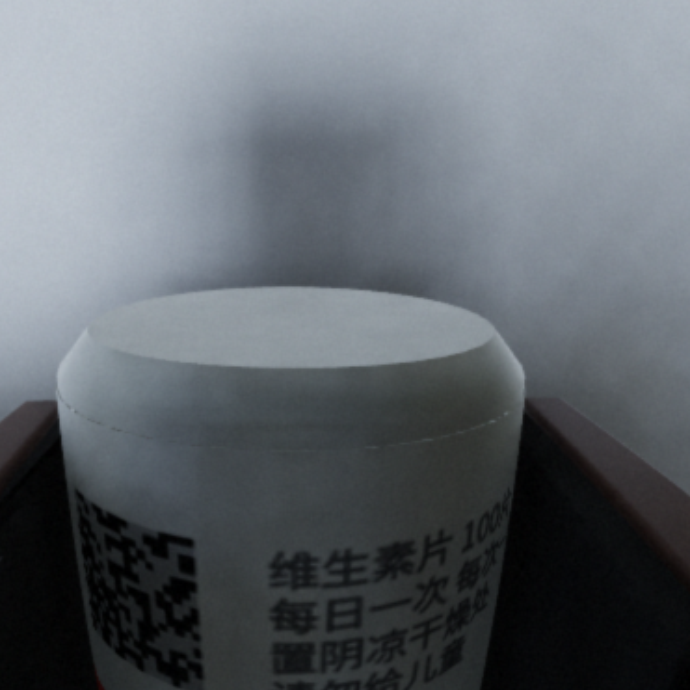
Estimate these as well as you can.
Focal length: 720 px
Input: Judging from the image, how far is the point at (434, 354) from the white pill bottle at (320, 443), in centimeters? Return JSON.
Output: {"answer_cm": 1.0}
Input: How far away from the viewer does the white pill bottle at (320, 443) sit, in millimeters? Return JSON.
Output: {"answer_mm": 39}
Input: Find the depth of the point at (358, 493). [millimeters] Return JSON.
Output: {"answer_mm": 40}
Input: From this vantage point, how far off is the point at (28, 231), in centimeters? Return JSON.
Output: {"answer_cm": 8.2}
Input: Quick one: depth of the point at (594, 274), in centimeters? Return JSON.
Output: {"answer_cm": 8.9}
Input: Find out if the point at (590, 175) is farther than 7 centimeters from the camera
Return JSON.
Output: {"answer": true}
